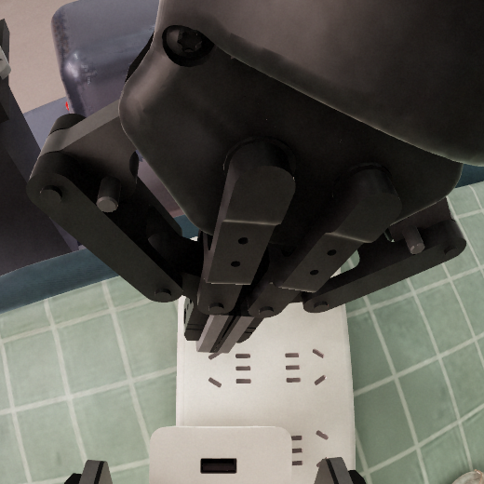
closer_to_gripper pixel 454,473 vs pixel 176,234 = pixel 176,234
